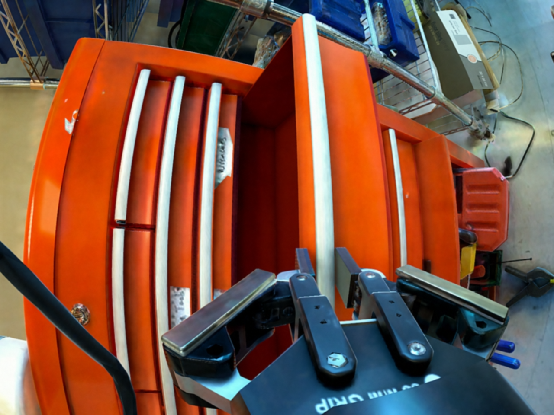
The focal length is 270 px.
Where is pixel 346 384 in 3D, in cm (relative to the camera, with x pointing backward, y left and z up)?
(-6.4, -1.9, -4.9)

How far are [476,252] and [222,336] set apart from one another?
0.71m

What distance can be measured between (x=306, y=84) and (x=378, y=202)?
0.11 meters

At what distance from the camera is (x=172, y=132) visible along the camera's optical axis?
0.885 ft

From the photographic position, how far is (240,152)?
0.39 m

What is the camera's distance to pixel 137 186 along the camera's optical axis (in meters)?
0.26

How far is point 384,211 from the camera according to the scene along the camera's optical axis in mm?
217

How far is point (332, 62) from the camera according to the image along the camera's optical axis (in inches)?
8.94

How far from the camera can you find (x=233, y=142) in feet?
1.05

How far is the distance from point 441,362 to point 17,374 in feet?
1.02

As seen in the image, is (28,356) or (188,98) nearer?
(28,356)

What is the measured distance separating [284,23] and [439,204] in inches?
15.25

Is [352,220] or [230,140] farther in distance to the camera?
[230,140]

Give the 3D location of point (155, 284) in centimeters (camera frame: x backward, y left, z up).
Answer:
(-24.2, 11.8, -7.5)

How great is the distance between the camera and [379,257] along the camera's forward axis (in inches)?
8.18

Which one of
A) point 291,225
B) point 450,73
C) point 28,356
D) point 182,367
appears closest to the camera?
point 182,367

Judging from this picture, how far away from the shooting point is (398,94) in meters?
0.76
